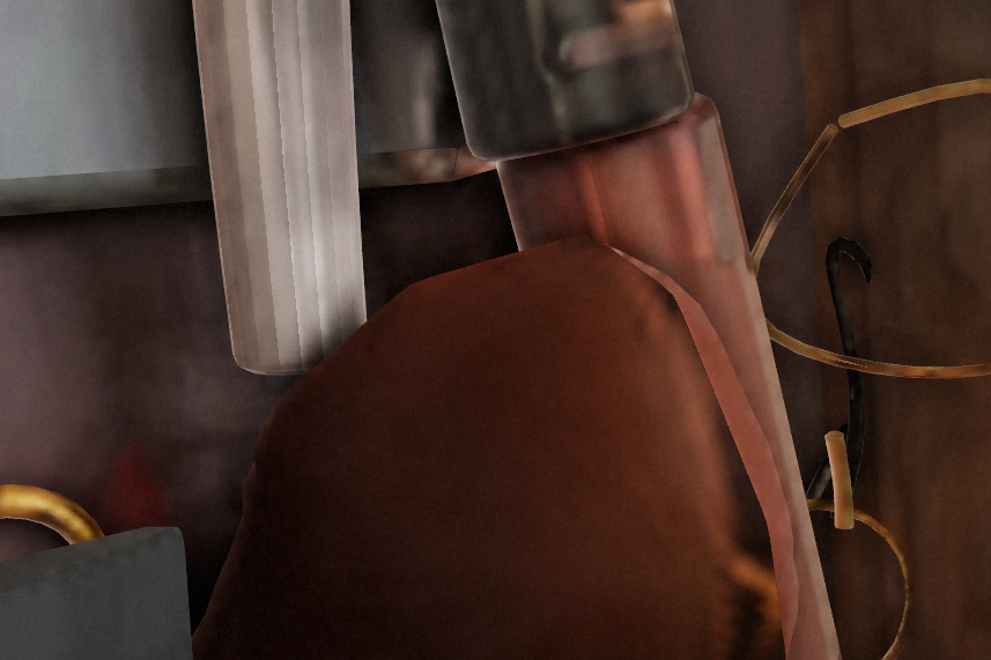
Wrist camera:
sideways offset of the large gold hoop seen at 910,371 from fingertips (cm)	right: 3.1
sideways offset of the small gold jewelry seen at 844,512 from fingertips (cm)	right: 2.5
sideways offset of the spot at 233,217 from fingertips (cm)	left: 2.8
